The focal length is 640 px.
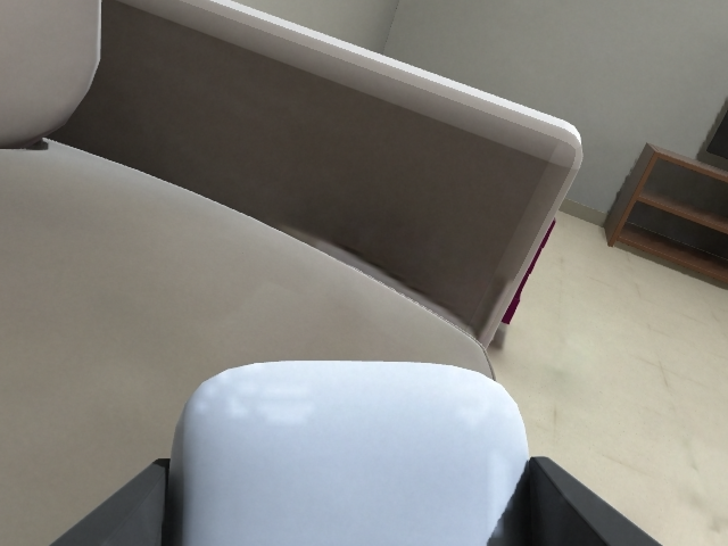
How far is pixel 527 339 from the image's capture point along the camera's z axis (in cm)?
186.8

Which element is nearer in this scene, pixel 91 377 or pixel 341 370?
pixel 341 370

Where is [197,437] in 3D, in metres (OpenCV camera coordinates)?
(-0.025, 0.025, 0.098)

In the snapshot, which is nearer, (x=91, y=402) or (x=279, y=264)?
(x=91, y=402)

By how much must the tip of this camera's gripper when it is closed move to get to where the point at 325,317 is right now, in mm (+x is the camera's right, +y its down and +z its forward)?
(-26, -3, 360)

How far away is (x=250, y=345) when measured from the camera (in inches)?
15.35

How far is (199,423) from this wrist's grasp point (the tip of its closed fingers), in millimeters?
29

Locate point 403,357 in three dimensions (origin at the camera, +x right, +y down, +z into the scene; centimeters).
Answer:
(2.9, 6.3, 47.9)

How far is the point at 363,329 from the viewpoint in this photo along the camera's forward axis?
48.5cm

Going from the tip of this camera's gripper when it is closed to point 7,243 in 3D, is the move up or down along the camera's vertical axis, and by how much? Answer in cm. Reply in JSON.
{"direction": "up", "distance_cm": 5.3}

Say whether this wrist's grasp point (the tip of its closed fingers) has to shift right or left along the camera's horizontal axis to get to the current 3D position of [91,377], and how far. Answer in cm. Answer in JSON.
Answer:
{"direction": "left", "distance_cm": 12.8}

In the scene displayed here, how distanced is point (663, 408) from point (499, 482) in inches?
72.53

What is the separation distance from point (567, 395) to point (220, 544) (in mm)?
1649

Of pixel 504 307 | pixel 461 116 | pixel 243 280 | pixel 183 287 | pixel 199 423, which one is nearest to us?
pixel 199 423

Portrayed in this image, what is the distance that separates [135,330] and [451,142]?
35.5cm

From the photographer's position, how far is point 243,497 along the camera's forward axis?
95mm

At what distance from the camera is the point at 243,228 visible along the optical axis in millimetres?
581

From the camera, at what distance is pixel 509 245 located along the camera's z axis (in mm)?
608

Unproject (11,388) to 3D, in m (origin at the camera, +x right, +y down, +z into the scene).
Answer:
(-0.154, 0.051, 0.281)

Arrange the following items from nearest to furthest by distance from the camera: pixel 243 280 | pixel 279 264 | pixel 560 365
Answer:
pixel 243 280 → pixel 279 264 → pixel 560 365

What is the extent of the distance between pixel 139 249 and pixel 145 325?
85 mm

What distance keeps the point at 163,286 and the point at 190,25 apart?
1.155 feet

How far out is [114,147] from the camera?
70.4 cm

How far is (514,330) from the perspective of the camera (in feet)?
6.232

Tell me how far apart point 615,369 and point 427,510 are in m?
1.935

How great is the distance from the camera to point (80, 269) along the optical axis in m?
0.374

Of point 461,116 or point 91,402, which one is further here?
point 461,116
